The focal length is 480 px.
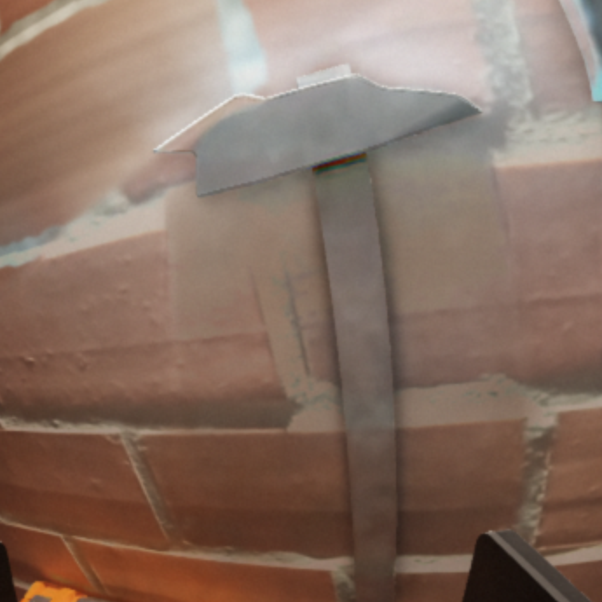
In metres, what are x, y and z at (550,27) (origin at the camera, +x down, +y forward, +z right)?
(-0.145, 0.208, 0.137)

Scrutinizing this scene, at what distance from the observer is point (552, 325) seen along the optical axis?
26.4 centimetres

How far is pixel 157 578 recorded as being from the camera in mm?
437

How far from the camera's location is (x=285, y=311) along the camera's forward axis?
0.975 ft

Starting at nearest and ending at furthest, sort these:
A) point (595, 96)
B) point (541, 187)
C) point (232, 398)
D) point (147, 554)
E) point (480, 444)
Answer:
1. point (595, 96)
2. point (541, 187)
3. point (480, 444)
4. point (232, 398)
5. point (147, 554)

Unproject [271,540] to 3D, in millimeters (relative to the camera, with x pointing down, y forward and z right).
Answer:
(202, 375, -20)

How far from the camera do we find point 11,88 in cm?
27.5

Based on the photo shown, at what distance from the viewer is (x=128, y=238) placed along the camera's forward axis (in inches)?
11.83

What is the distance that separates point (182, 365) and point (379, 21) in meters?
0.252

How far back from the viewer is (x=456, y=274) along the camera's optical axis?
267 millimetres

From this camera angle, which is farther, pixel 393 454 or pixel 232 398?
pixel 232 398

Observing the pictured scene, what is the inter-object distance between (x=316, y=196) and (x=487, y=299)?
0.114m

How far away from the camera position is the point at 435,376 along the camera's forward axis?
11.48 inches

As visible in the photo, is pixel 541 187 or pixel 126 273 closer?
pixel 541 187

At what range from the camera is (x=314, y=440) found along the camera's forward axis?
12.89 inches

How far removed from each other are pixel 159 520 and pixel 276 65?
383 millimetres

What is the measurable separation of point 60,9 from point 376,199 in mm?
236

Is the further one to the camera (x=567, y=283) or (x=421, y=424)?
(x=421, y=424)

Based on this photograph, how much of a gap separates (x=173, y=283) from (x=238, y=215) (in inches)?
2.56

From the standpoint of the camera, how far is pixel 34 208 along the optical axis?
0.307 meters

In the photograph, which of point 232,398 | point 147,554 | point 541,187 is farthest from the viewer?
point 147,554

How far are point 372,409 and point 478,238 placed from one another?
0.123 m

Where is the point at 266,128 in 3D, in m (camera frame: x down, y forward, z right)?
(-0.089, 0.239, -0.016)
